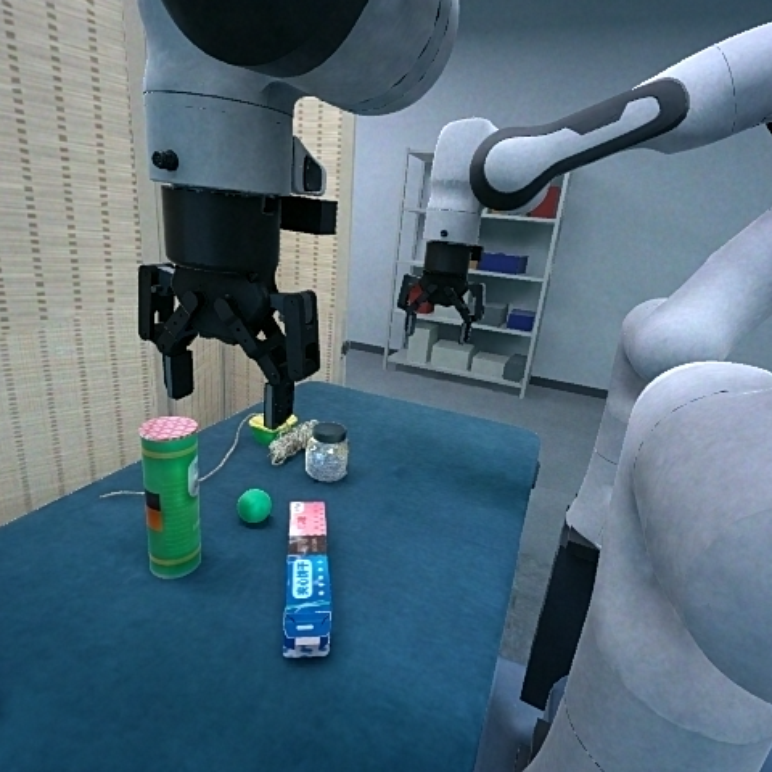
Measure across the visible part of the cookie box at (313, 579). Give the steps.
Real size ≈ 5.3 cm
Edges: (286, 579), (329, 579)
Apparent size = 329 - 286 = 43 px
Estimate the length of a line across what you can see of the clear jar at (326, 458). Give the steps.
Real size ≈ 7.9 cm
Edges: (305, 458), (348, 460)
Apparent size = √((348 - 305)² + (460 - 458)²) = 43 px
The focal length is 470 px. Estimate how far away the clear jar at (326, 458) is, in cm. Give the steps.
Distance from the camera = focal length · real size / apparent size = 470 · 7.9 / 43 = 86.3 cm
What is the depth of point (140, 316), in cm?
35.6
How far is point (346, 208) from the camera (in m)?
1.296
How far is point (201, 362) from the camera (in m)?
1.413
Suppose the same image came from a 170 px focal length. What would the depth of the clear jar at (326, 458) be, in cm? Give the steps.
Distance from the camera = focal length · real size / apparent size = 170 · 7.9 / 43 = 31.2 cm
